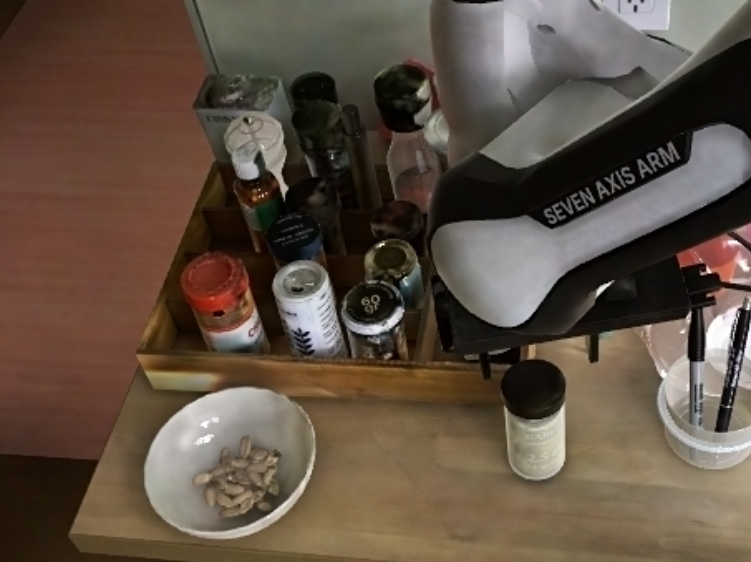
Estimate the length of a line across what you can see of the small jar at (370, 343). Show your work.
Real size ~ 5.1 cm
Edge pixels: (349, 348), (405, 337)
Size in the image = sqrt((405 - 349)**2 + (348 - 337)**2) = 57 px
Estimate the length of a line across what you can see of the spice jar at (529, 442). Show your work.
Real size ~ 4.8 cm
Edge pixels: (507, 443), (564, 441)
Size in the image = sqrt((564 - 507)**2 + (443 - 441)**2) = 57 px
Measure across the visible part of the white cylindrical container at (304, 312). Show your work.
Real size ~ 4.7 cm
Edge pixels: (281, 319), (334, 305)
Size in the image = sqrt((334 - 281)**2 + (319 - 305)**2) = 55 px
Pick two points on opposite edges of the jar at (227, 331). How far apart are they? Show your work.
Real size ~ 5.2 cm
Edge pixels: (204, 339), (260, 320)
Size in the image = sqrt((260 - 204)**2 + (339 - 320)**2) = 59 px
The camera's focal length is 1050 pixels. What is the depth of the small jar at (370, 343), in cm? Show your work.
Depth = focal length * real size / size in the image = 1050 * 5.1 / 57 = 93.9 cm
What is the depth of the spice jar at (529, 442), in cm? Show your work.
Depth = focal length * real size / size in the image = 1050 * 4.8 / 57 = 88.4 cm
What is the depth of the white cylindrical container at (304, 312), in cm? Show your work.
Depth = focal length * real size / size in the image = 1050 * 4.7 / 55 = 89.7 cm
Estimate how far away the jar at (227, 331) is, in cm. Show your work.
Depth = focal length * real size / size in the image = 1050 * 5.2 / 59 = 92.5 cm
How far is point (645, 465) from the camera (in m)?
0.903
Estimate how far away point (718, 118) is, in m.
0.368
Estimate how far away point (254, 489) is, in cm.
91.1
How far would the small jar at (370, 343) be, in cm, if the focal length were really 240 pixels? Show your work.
Depth = focal length * real size / size in the image = 240 * 5.1 / 57 = 21.5 cm
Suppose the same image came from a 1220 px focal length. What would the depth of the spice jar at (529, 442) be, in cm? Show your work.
Depth = focal length * real size / size in the image = 1220 * 4.8 / 57 = 102.7 cm
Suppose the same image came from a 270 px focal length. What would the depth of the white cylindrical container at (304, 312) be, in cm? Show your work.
Depth = focal length * real size / size in the image = 270 * 4.7 / 55 = 23.1 cm
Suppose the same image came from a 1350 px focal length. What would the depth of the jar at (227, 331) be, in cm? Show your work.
Depth = focal length * real size / size in the image = 1350 * 5.2 / 59 = 119.0 cm
